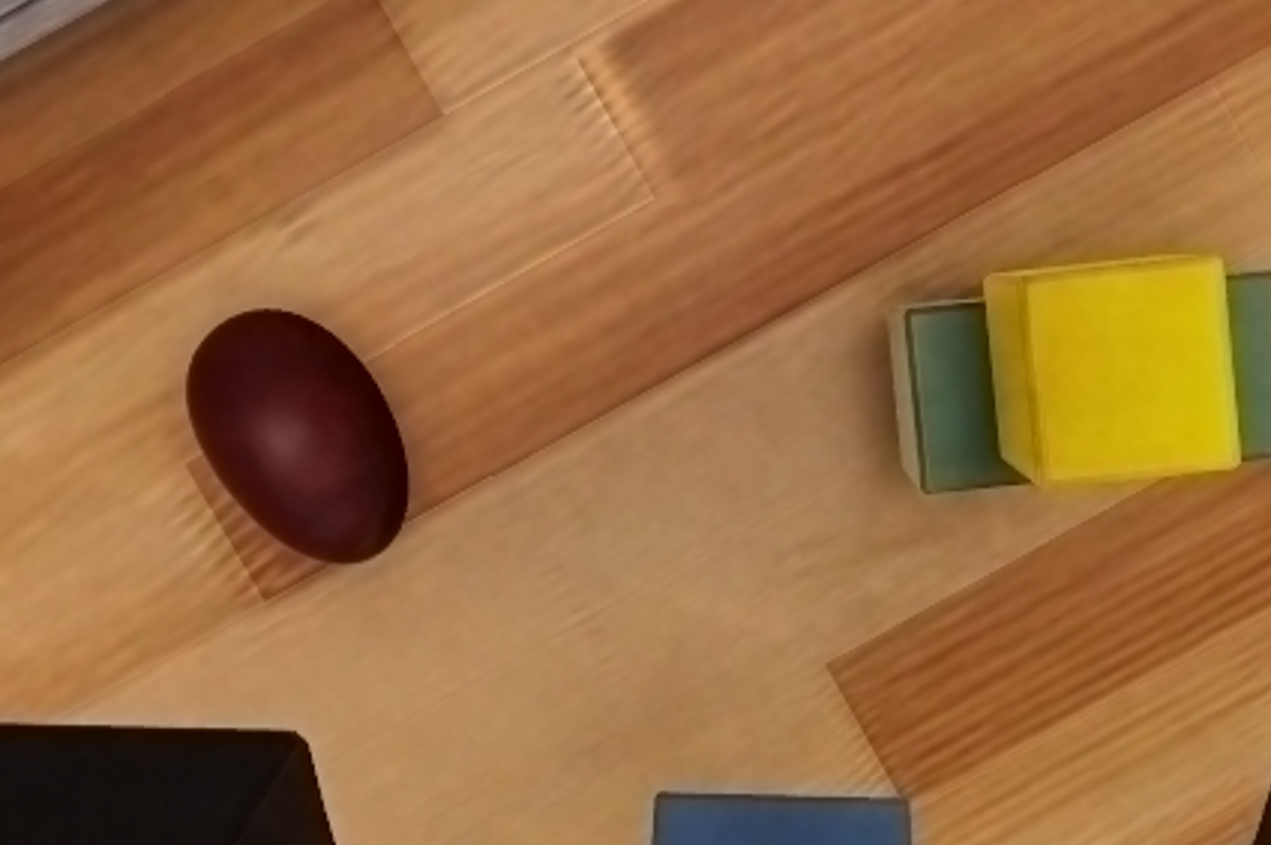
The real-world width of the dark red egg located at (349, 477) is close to 3.1 centimetres.
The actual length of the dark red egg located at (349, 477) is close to 4.9 centimetres.
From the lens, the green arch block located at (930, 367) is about 21.1 centimetres away.
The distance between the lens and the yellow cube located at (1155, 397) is 18.2 centimetres.
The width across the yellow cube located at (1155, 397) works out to 3.6 centimetres.
